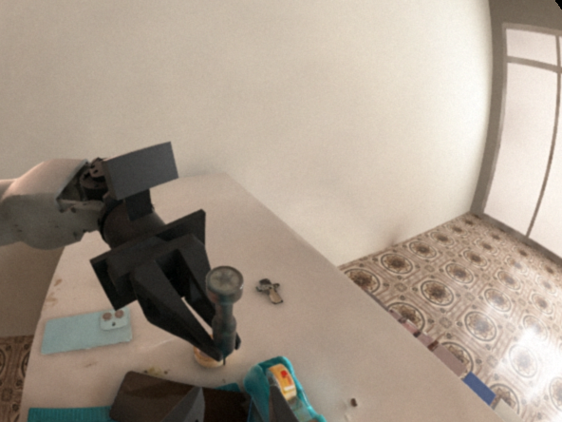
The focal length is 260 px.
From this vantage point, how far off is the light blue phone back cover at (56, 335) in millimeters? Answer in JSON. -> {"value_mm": 258}
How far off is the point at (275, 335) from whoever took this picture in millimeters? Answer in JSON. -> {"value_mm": 344}
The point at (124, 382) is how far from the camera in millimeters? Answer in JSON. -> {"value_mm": 223}
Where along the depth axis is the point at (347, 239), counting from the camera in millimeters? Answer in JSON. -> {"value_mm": 1698}
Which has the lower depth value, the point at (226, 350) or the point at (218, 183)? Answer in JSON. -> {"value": "point at (226, 350)"}
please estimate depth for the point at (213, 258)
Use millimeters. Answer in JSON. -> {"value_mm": 511}
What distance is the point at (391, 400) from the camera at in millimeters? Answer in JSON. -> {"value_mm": 243}
